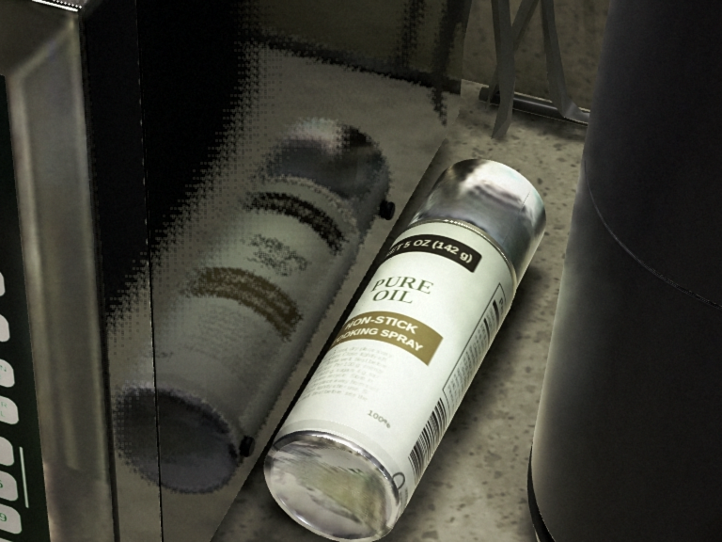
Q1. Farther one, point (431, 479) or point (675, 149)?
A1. Point (431, 479), by depth.

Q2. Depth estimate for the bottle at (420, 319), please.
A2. Approximately 77.5 centimeters.

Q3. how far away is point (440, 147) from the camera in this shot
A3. Looks like 93.5 centimeters.

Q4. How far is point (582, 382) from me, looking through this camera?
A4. The depth is 68.9 centimeters.

